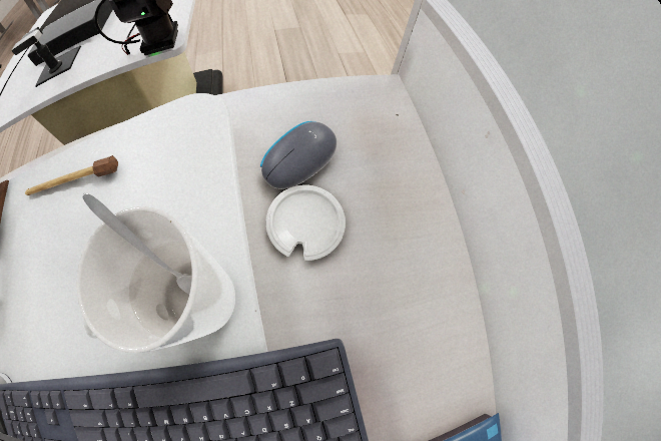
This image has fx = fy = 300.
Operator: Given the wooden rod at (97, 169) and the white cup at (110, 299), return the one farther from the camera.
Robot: The wooden rod, it's more distant.
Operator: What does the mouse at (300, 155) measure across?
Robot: My estimate is 6.2 centimeters.
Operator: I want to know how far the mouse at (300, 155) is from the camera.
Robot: Estimated at 32.7 centimeters.
